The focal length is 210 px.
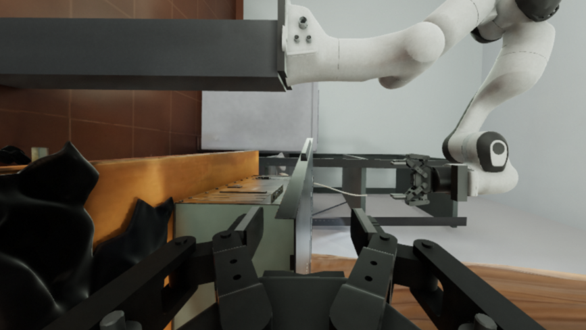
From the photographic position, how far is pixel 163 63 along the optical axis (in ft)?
1.824

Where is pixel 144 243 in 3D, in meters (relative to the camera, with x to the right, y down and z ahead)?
(-0.153, 0.082, 0.246)

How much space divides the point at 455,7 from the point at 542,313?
2.943 ft

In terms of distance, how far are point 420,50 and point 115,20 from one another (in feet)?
2.441

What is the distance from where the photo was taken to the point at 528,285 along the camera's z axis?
60.7 centimetres

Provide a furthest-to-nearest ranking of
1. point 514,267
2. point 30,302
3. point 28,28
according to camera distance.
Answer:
point 514,267 → point 28,28 → point 30,302

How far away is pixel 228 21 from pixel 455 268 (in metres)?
0.640

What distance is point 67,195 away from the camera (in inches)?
6.87

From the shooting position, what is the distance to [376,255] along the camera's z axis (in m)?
0.081

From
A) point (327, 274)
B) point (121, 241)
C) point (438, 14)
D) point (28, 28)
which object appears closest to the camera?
point (327, 274)

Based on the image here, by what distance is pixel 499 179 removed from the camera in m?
0.504

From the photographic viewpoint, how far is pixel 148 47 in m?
0.557

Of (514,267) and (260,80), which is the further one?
(514,267)

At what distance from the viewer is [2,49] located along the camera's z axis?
1.979 ft

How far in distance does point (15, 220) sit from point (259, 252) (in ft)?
0.706

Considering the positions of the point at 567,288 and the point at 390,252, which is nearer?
the point at 390,252

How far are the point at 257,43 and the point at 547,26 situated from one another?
749 millimetres

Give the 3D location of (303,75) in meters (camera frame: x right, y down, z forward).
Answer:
(0.036, -0.243, 0.554)

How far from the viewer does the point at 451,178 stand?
508mm

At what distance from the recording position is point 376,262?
77 mm

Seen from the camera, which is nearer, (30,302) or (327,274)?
(327,274)

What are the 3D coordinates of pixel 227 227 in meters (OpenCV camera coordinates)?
(-0.085, 0.084, 0.305)

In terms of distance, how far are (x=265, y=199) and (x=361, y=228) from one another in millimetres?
219
